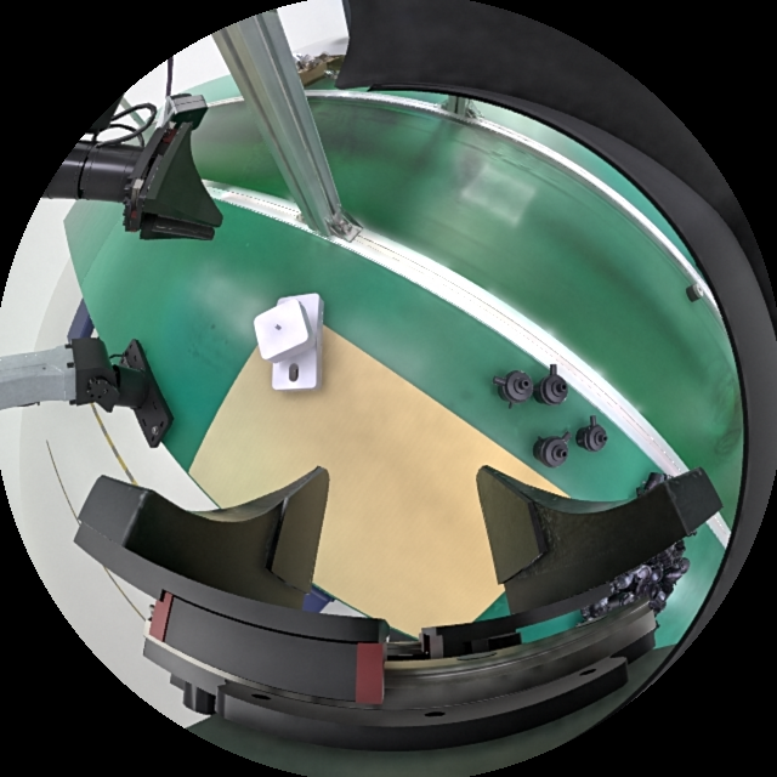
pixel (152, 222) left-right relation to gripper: Left
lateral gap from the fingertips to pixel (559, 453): 16.8 centimetres right
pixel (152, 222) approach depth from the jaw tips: 13.5 centimetres
